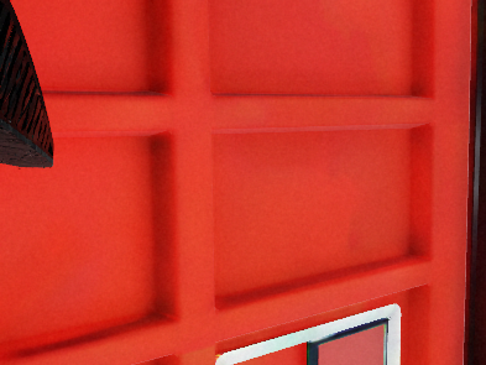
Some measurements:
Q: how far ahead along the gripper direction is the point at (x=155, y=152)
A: Roughly 87 millimeters
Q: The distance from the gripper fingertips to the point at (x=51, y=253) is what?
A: Roughly 72 millimeters
